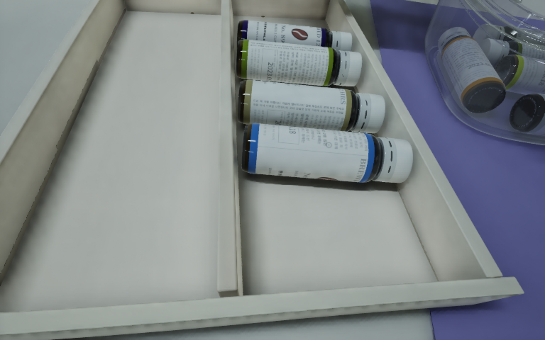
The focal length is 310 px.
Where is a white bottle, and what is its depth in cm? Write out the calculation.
Position in the image: (351, 156)
Edges: (242, 147), (382, 159)
Apparent size = sqrt((382 - 242)^2 + (159 - 147)^2) = 141 px
Real size ≈ 6.3 cm
Distance = focal length * real size / apparent size = 310 * 6.3 / 141 = 13.9 cm
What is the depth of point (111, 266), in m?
0.12
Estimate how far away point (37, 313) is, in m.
0.08
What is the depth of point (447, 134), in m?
0.19
